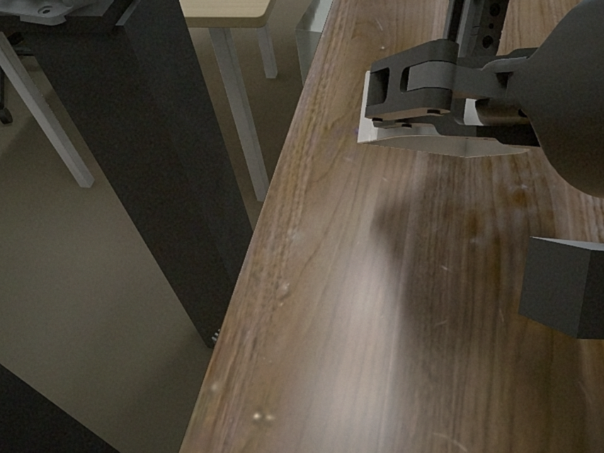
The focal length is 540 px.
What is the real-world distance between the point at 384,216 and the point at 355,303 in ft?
0.242

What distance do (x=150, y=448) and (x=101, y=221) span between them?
714mm

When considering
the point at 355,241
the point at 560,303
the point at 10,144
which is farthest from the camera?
the point at 10,144

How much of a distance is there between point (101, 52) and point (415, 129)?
0.494 m

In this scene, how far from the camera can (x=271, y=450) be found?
0.294 metres

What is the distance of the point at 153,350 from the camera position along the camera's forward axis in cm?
132.1

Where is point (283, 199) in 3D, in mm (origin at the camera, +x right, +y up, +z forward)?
(-14, 20, 406)

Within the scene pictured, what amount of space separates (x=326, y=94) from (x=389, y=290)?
0.688ft

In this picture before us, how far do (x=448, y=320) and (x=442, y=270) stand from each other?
0.037 meters

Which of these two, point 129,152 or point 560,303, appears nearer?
point 560,303

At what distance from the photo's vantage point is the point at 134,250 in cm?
152.5

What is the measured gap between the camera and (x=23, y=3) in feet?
2.002

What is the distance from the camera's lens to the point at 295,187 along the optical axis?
0.413 m

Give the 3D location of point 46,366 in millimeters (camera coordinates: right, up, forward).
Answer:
(-631, -345, 1330)

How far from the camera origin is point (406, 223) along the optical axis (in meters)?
0.378

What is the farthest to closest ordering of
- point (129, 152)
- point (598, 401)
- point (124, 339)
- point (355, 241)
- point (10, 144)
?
point (10, 144)
point (124, 339)
point (129, 152)
point (355, 241)
point (598, 401)

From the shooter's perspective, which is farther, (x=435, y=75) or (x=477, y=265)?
(x=477, y=265)

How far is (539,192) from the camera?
0.381 metres

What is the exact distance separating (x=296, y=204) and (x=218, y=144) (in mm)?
527

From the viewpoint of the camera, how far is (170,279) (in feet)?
3.482

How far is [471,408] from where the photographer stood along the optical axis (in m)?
0.294

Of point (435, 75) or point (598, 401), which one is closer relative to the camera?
point (435, 75)

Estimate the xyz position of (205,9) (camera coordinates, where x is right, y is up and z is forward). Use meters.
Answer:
(-0.195, 0.440, 1.088)
